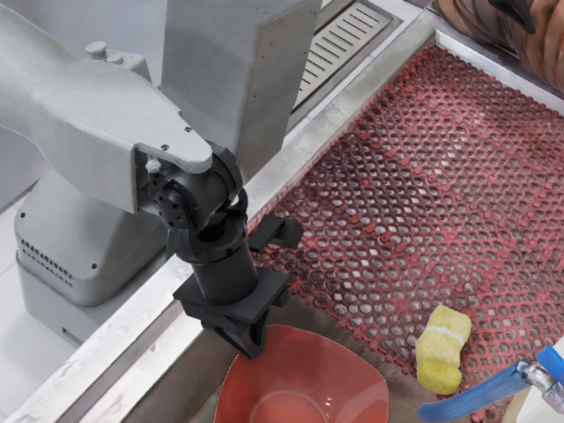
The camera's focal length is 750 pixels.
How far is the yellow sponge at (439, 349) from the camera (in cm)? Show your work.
True size ≈ 5.2 cm
Edges: (415, 344), (459, 353)
Size in pixels = √((459 - 415)² + (353 - 344)²) = 45 px
Distance from the camera = focal length × true size / size in pixels = 750 × 5.2 / 45 = 86.7 cm
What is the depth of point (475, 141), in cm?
114.4
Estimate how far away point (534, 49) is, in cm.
119.0
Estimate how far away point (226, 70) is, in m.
1.059
